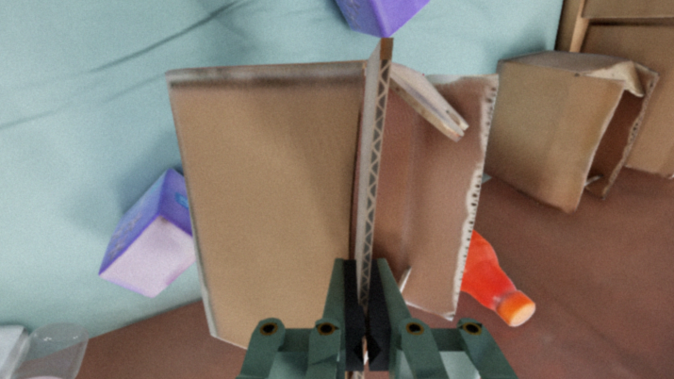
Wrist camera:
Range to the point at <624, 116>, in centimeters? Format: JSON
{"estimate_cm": 47.3}
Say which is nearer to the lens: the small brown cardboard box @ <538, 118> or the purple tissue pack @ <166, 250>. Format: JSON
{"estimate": "purple tissue pack"}
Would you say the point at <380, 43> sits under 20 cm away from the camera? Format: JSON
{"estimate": true}
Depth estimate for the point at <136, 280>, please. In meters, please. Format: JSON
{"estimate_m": 0.351}
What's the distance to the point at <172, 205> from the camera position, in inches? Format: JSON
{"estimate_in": 14.2}
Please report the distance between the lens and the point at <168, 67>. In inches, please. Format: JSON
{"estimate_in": 15.1}
